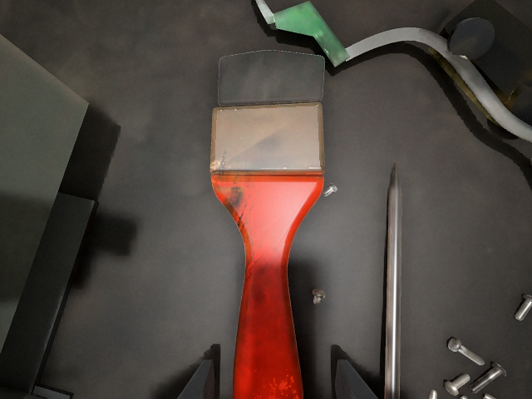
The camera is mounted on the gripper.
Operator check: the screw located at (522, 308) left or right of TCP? Right
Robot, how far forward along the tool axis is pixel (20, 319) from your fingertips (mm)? 21mm
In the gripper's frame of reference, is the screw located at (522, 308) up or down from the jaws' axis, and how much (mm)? Up by 13mm
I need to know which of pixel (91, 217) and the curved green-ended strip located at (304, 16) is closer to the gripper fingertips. Pixel (91, 217)
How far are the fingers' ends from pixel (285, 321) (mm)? 17mm
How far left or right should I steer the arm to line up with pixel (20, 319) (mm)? Left by 107mm
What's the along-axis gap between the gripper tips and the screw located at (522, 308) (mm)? 18mm
